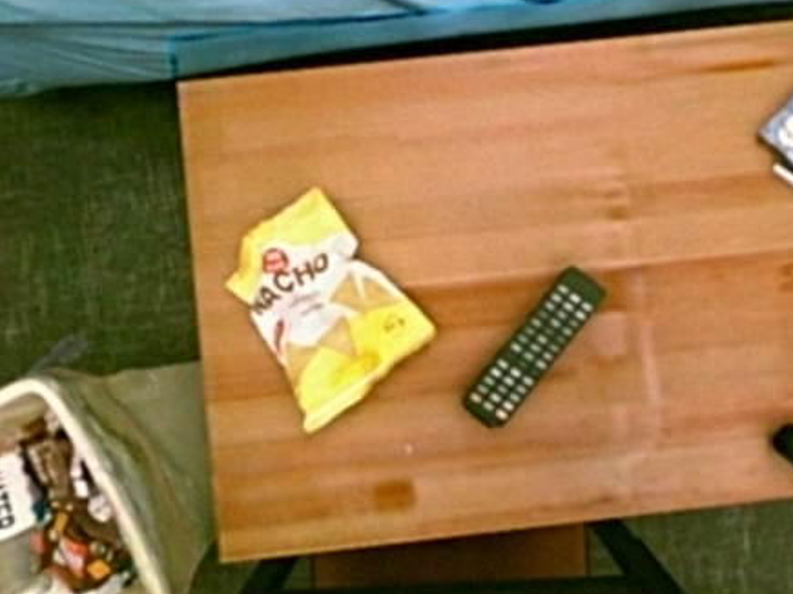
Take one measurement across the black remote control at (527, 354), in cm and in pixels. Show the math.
Physical span: about 16.3 cm
Edges: (476, 419), (590, 277)
Span in pixels = sqrt((590 - 476)^2 + (419 - 277)^2) = 182 px
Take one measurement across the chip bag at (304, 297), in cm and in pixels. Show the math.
Physical span: about 16.7 cm
Edges: (250, 231), (373, 382)
Span in pixels = sqrt((373 - 250)^2 + (382 - 231)^2) = 195 px
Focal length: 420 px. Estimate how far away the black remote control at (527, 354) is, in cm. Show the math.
Distance from the camera = focal length * physical span / span in pixels = 420 * 16.3 / 182 = 37.6 cm
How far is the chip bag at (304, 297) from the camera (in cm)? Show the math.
Distance from the camera = focal length * physical span / span in pixels = 420 * 16.7 / 195 = 36.0 cm
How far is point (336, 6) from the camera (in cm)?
59.9
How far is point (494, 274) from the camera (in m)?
0.40
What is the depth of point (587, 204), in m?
0.40
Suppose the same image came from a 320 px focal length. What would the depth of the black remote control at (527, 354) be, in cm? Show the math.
Distance from the camera = focal length * physical span / span in pixels = 320 * 16.3 / 182 = 28.7 cm
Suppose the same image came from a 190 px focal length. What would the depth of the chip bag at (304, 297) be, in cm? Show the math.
Distance from the camera = focal length * physical span / span in pixels = 190 * 16.7 / 195 = 16.3 cm
